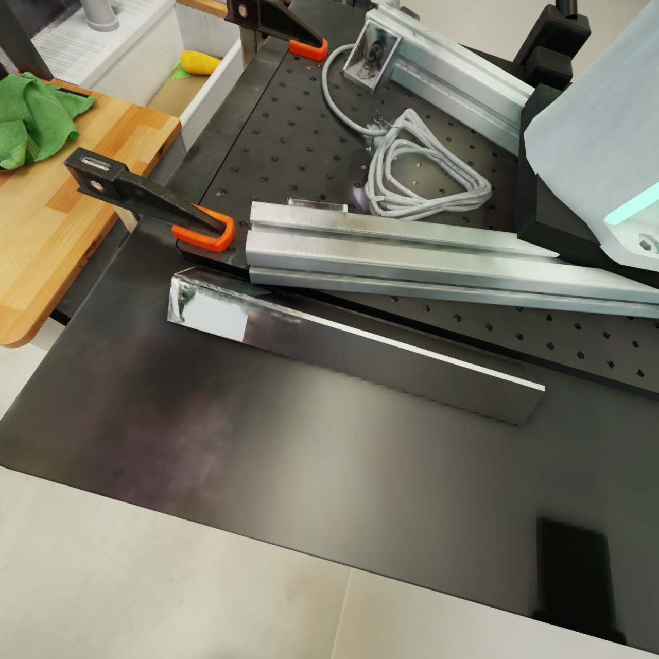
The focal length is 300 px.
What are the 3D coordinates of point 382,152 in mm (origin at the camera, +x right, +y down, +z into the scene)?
(45, -149, 254)

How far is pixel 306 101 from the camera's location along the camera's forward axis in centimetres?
29.9

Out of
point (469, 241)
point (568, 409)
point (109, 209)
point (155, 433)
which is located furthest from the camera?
point (109, 209)

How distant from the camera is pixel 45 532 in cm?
70.1

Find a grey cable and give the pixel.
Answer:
(373, 133)

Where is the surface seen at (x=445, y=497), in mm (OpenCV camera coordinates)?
(74, 107, 192)

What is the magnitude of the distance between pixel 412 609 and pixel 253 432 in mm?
886

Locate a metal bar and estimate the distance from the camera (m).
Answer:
[248,301], 0.196 m

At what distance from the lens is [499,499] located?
197 mm

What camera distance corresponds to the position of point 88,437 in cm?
17.6

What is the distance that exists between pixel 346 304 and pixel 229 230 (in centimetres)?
10.0

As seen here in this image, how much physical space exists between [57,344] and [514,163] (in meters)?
0.424

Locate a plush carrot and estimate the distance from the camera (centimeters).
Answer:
(189, 60), 61.7 centimeters

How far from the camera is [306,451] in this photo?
190 mm

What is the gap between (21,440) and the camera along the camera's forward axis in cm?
17.0

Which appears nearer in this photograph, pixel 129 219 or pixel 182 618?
pixel 129 219

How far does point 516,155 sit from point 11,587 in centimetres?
121.1

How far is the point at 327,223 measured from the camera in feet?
0.638

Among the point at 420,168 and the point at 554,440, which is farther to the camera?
the point at 420,168

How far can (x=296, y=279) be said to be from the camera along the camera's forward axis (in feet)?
0.679
